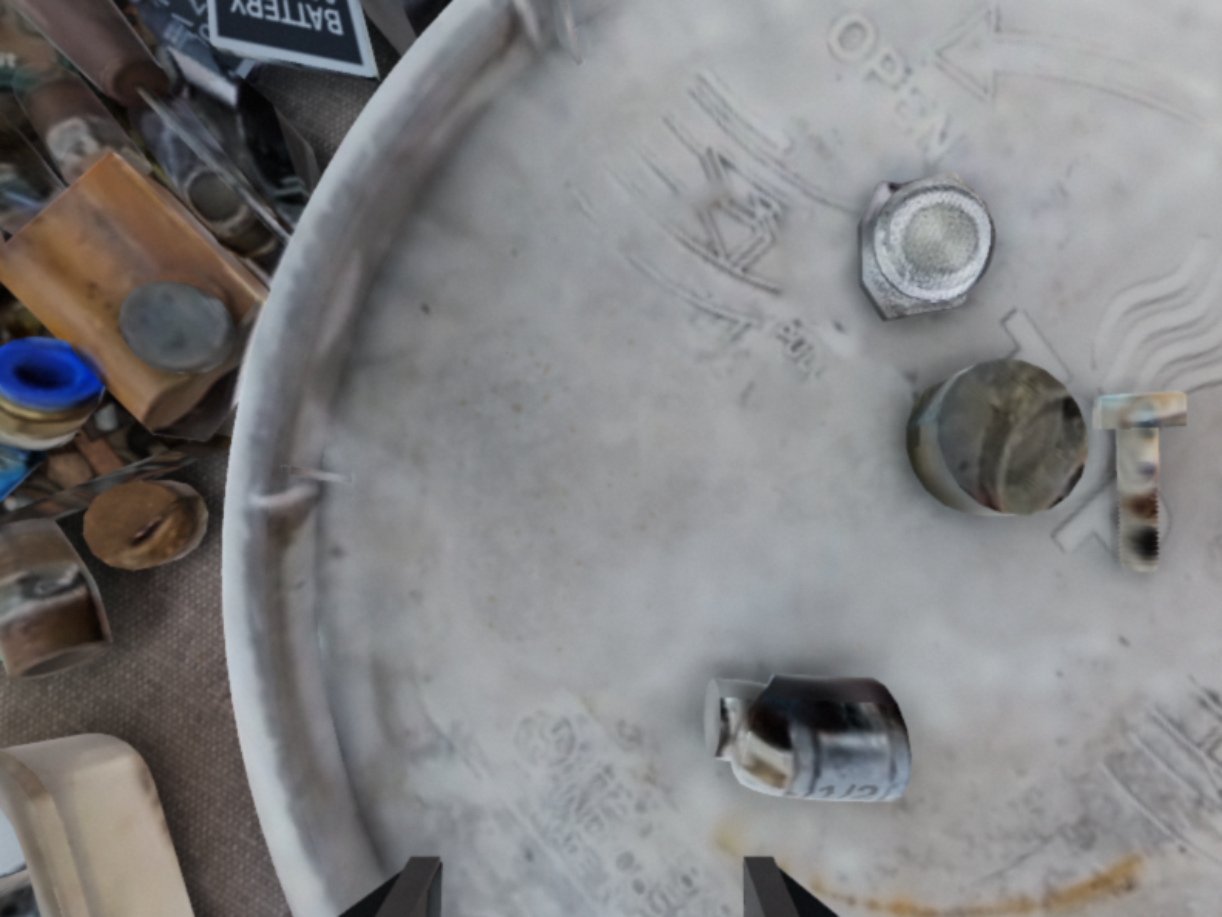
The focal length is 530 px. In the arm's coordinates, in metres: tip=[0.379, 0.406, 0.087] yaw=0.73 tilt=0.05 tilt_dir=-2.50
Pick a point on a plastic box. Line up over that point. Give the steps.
Plastic box: pixel (124, 906)
Where the gripper would land: (608, 788)
Offset right in the image ≈ -0.129 m
Offset up in the image ≈ -0.024 m
Image right, in the arm's axes = (cos(yaw), sin(yaw)) = (cos(0.73), sin(0.73)) = (0.745, 0.667)
Image up, in the arm's axes = (-sin(yaw), cos(yaw)) = (-0.667, 0.745)
Move = offset right * image right + offset up * image up = -0.129 * (0.745, 0.667) + (-0.024) * (-0.667, 0.745) = (-0.080, -0.104) m
New position = tip + move = (0.379, 0.406) + (-0.080, -0.104) = (0.299, 0.302) m
Distance to move = sqrt((-0.080)^2 + (-0.104)^2) = 0.131 m
Lined up already (within 0.02 m)? 0.131 >= 0.02, so no
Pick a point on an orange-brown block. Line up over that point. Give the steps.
Orange-brown block: pixel (77, 275)
Where the gripper would land: (608, 788)
Offset right in the image ≈ -0.141 m
Offset up in the image ≈ 0.145 m
Image right, in the arm's axes = (cos(yaw), sin(yaw)) = (cos(0.73), sin(0.73)) = (0.745, 0.667)
Image up, in the arm's axes = (-sin(yaw), cos(yaw)) = (-0.667, 0.745)
Move = offset right * image right + offset up * image up = -0.141 * (0.745, 0.667) + 0.145 * (-0.667, 0.745) = (-0.202, 0.014) m
New position = tip + move = (0.379, 0.406) + (-0.202, 0.014) = (0.177, 0.420) m
Distance to move = sqrt((-0.202)^2 + 0.014^2) = 0.202 m
Lined up already (within 0.02 m)? 0.202 >= 0.02, so no
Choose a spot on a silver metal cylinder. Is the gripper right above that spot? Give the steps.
Silver metal cylinder: pixel (773, 749)
Where the gripper would land: (608, 788)
Offset right in the image ≈ 0.042 m
Offset up in the image ≈ 0.026 m
Image right, in the arm's axes = (cos(yaw), sin(yaw)) = (cos(0.73), sin(0.73)) = (0.745, 0.667)
Image up, in the arm's axes = (-sin(yaw), cos(yaw)) = (-0.667, 0.745)
Move = offset right * image right + offset up * image up = 0.042 * (0.745, 0.667) + 0.026 * (-0.667, 0.745) = (0.014, 0.047) m
New position = tip + move = (0.379, 0.406) + (0.014, 0.047) = (0.393, 0.453) m
Distance to move = sqrt(0.014^2 + 0.047^2) = 0.049 m
Lined up (within 0.02 m)? 0.049 >= 0.02, so no
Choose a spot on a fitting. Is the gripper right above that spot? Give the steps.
Fitting: pixel (25, 411)
Where the gripper would land: (608, 788)
Offset right in the image ≈ -0.143 m
Offset up in the image ≈ 0.107 m
Image right, in the arm's axes = (cos(yaw), sin(yaw)) = (cos(0.73), sin(0.73)) = (0.745, 0.667)
Image up, in the arm's axes = (-sin(yaw), cos(yaw)) = (-0.667, 0.745)
Move = offset right * image right + offset up * image up = -0.143 * (0.745, 0.667) + 0.107 * (-0.667, 0.745) = (-0.178, -0.016) m
New position = tip + move = (0.379, 0.406) + (-0.178, -0.016) = (0.201, 0.390) m
Distance to move = sqrt((-0.178)^2 + (-0.016)^2) = 0.179 m
Lined up (within 0.02 m)? 0.179 >= 0.02, so no
